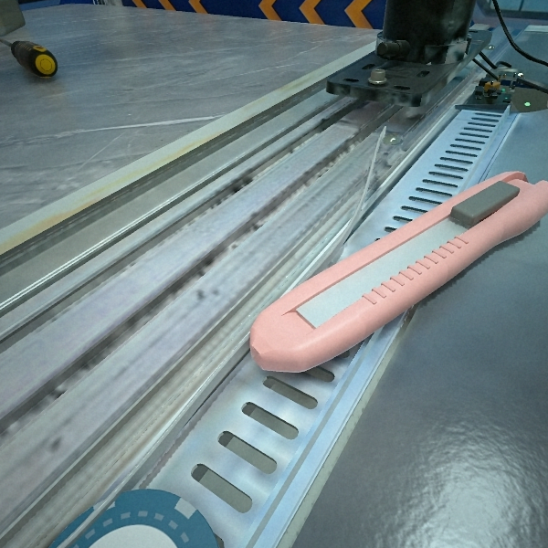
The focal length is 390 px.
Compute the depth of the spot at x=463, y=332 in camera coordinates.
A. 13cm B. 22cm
A

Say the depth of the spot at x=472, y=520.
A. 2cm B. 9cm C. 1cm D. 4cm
B

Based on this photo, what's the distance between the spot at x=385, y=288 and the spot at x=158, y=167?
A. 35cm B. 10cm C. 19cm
C

